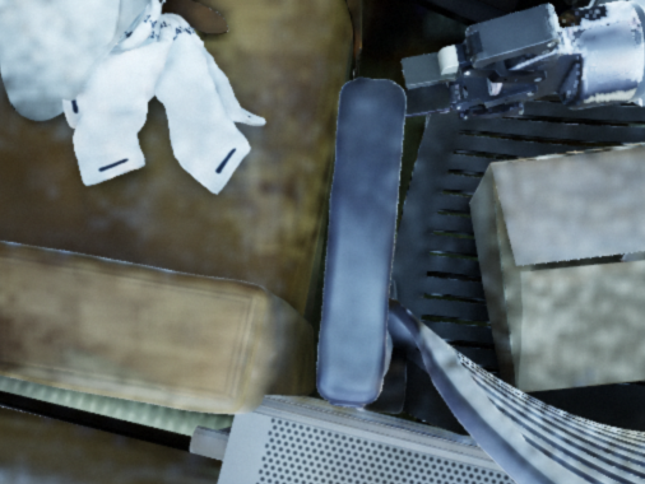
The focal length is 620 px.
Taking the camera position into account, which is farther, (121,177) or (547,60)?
(121,177)

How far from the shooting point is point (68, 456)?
0.760 m

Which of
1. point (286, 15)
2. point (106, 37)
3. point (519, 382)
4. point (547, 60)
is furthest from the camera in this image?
point (286, 15)

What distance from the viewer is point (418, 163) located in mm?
758

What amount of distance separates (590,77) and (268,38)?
1.578 ft

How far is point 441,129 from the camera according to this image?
0.767m

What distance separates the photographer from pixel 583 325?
58.7 centimetres

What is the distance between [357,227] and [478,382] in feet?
0.494

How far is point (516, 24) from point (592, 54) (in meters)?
0.065

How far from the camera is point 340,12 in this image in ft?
2.837

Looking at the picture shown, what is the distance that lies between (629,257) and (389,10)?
2.775ft

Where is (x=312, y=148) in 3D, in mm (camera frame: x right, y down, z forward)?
(-13, -123, 823)

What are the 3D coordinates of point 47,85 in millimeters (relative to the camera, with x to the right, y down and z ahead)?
(-331, -188, 754)

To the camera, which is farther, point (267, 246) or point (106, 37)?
point (267, 246)

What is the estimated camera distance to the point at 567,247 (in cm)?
60.2

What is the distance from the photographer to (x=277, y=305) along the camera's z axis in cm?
56.7

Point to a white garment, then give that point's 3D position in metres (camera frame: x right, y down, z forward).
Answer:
(168, 40), at (-0.184, -0.242, 0.748)

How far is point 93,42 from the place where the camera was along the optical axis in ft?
2.342
